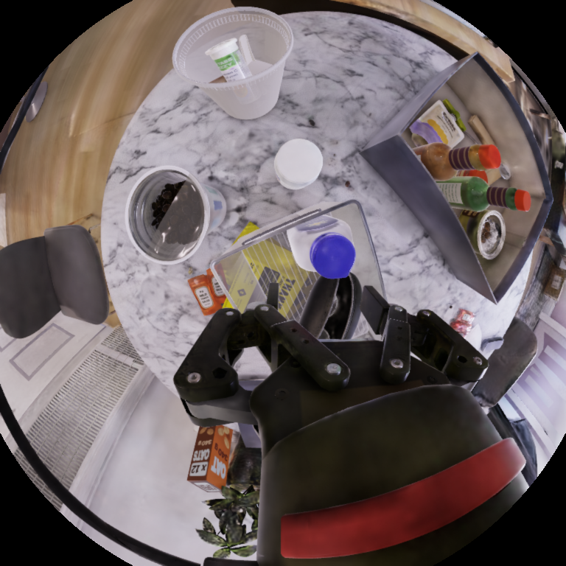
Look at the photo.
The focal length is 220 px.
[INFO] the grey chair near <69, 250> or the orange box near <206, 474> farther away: the grey chair
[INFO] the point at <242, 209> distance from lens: 12.0 inches
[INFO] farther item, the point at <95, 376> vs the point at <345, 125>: the point at <95, 376>
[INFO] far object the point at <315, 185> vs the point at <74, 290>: the point at <74, 290>
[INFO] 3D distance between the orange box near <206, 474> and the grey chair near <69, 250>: 36.9 inches
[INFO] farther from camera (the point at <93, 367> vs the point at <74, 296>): the point at <93, 367>
